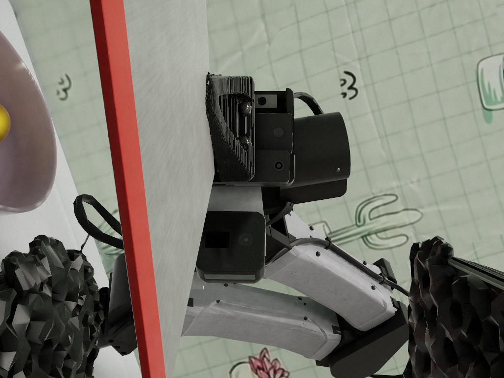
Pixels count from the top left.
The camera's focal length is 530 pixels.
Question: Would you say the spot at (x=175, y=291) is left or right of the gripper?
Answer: Left.

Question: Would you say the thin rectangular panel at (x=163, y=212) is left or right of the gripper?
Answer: Left.

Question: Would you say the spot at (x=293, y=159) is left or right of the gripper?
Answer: Right.

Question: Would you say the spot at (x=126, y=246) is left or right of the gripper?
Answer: Left.

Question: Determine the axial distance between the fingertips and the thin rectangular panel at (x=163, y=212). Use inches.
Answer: Around 2.9 inches.

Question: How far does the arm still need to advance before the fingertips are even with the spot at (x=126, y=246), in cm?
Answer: Around 4.0 centimeters.

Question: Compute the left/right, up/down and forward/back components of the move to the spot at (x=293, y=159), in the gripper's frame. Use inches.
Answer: Right 1.1 inches, down 3.2 inches and forward 10.2 inches.

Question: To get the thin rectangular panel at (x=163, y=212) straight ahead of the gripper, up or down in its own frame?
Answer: Down.

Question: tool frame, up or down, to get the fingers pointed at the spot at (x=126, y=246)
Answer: Down.

